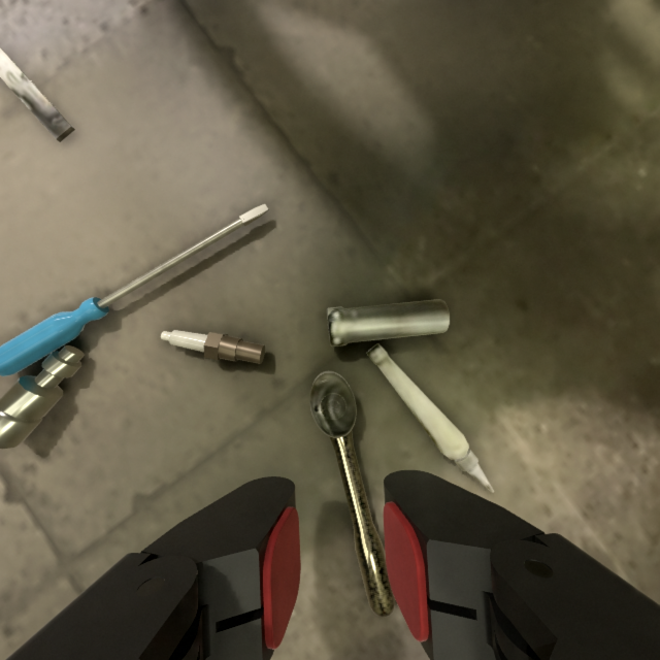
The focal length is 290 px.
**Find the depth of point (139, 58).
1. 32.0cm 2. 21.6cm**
2

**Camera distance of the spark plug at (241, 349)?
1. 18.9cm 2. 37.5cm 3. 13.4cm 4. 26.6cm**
1

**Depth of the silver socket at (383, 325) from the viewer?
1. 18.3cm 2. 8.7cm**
1

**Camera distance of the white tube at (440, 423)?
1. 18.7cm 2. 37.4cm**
1

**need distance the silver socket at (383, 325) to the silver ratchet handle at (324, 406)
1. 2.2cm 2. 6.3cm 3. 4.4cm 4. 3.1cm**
2

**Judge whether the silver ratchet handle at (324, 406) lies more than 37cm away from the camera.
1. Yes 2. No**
2

